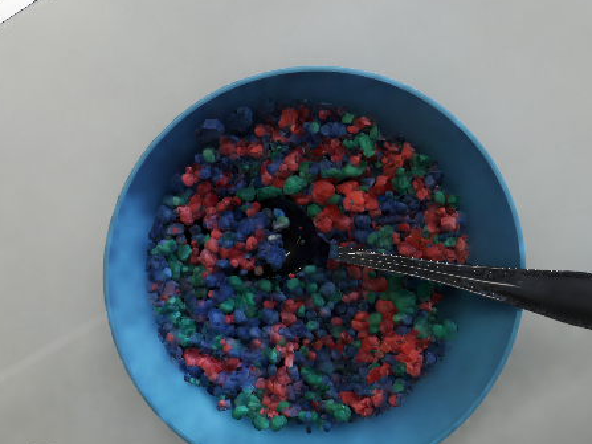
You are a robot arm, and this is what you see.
22 in — is the dark metal spoon at <510, 285> closer than that to the camera? Yes or no?
Answer: Yes.
Tell me how far into the scene the blue bowl at <492, 227> sits, measured from the camera.
Answer: 9.7 in.
Along the viewing direction, how far away is the surface at <368, 240>?
Answer: 10.3 in.
